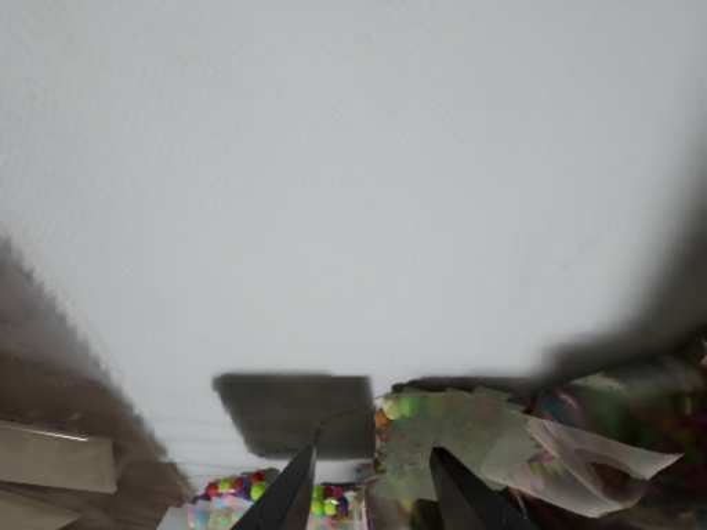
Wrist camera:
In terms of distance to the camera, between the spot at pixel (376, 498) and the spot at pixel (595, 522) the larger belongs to the spot at pixel (376, 498).
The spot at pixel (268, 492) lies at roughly 9.0 cm from the camera.
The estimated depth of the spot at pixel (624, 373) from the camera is 11.0 cm.
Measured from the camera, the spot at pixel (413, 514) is 14.3 cm away.
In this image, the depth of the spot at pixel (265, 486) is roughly 15.1 cm.
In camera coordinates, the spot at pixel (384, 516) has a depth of 14.8 cm.
